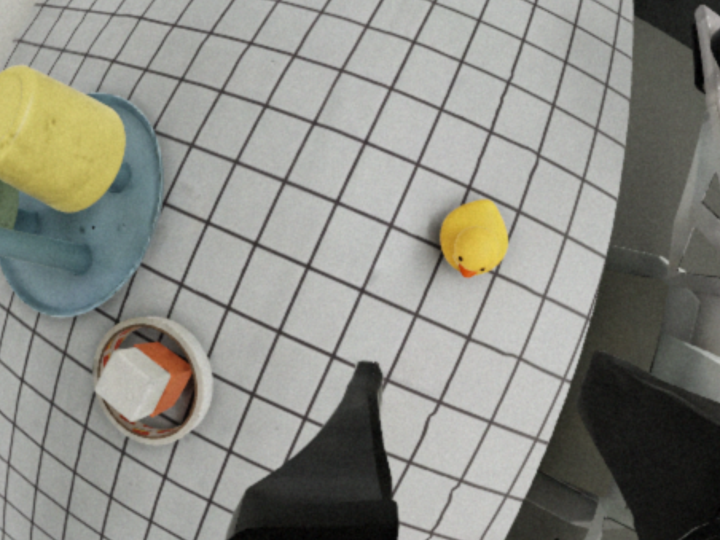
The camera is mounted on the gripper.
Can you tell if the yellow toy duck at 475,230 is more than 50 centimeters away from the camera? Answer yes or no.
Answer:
No
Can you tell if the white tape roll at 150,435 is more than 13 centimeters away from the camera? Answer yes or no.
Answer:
Yes
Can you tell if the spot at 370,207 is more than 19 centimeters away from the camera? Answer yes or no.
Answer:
Yes
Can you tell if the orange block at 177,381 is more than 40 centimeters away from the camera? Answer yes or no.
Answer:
No
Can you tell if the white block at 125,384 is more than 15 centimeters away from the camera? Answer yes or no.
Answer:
Yes
